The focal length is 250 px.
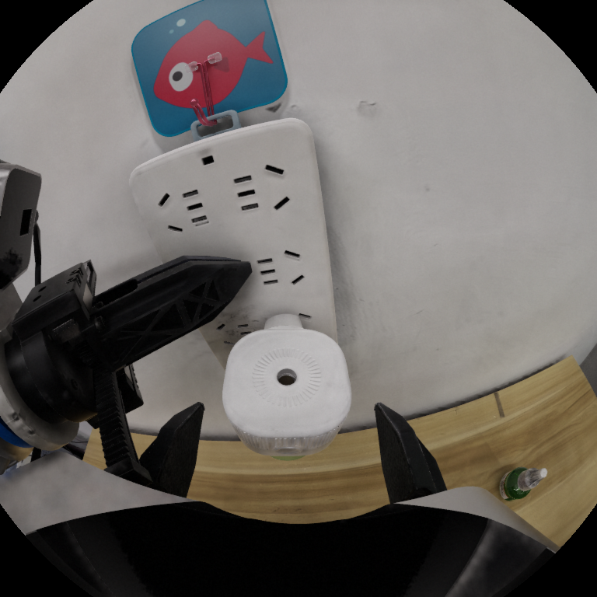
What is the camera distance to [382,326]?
19.4cm

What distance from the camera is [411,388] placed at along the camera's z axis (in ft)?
0.873

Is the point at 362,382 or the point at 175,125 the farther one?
the point at 362,382

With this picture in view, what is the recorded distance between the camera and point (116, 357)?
7.5 centimetres

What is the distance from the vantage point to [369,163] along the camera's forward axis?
0.378 feet

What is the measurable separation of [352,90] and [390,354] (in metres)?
0.210

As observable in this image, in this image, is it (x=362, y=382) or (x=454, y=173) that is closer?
(x=454, y=173)

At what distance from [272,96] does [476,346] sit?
0.287m

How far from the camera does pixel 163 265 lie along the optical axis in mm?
98

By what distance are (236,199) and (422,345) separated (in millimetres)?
203

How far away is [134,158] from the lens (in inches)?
4.11

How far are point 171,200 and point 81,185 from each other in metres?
0.090

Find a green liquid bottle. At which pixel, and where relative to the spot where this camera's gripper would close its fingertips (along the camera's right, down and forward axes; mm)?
(511,481), offset (267, 169, 54)

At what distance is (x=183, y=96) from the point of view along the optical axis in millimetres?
86

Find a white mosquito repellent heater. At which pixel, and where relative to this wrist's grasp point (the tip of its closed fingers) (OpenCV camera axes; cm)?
[253,382], offset (-1.3, -2.0, -1.2)

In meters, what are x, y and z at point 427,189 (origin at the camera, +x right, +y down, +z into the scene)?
(0.076, -0.064, 0.123)

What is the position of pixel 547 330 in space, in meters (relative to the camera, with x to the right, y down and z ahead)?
(0.347, 0.045, 0.221)

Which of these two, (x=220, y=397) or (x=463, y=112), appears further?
(x=220, y=397)

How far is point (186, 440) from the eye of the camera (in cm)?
8.6
